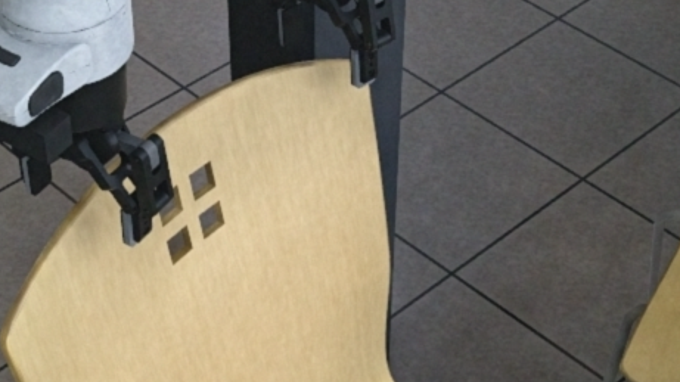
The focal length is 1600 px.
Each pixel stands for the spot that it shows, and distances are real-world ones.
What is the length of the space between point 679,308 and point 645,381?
10.6cm

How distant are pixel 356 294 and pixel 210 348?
17.9cm

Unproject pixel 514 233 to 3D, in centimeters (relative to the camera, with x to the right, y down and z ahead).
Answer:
(26.0, 6.4, 238.8)

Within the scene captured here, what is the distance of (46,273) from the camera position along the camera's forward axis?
3.840 ft

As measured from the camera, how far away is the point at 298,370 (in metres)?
1.463

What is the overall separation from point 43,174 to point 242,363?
293mm

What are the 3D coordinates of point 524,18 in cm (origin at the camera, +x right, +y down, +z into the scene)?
(32.2, -30.1, 279.4)

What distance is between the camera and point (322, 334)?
4.821ft

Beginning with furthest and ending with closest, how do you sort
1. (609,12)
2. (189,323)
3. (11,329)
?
1. (609,12)
2. (189,323)
3. (11,329)

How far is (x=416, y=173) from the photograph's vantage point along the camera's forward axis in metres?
2.487

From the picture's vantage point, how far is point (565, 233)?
94.05 inches

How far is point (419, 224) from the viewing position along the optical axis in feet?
7.873

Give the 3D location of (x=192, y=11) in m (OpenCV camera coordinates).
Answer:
(-0.258, -0.314, 2.800)

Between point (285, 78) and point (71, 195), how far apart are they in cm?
117.1

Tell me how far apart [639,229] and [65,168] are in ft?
2.899

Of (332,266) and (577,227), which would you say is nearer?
(332,266)

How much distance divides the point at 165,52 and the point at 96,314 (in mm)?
1521

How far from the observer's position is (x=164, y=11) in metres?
2.799

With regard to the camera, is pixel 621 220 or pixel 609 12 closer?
pixel 621 220

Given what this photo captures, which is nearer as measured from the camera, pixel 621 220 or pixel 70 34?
pixel 70 34

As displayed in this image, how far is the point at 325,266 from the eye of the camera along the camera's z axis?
4.721 ft

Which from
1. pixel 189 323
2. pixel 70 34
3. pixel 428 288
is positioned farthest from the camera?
pixel 428 288

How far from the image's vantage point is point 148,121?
257.3 cm
